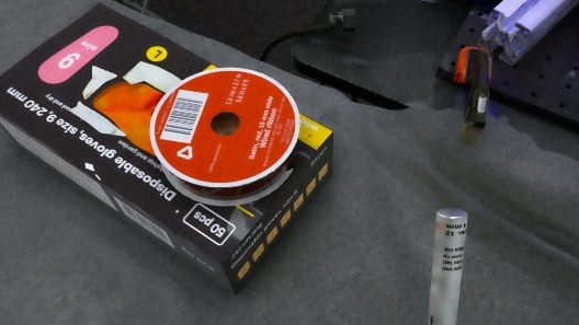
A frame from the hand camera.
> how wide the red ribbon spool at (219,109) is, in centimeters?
9.7 centimeters
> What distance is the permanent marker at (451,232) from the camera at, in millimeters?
195 millimeters
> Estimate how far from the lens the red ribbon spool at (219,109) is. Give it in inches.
12.6 inches
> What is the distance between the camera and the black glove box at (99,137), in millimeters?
337 millimeters
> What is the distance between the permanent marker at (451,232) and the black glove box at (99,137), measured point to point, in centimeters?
26.1 centimeters
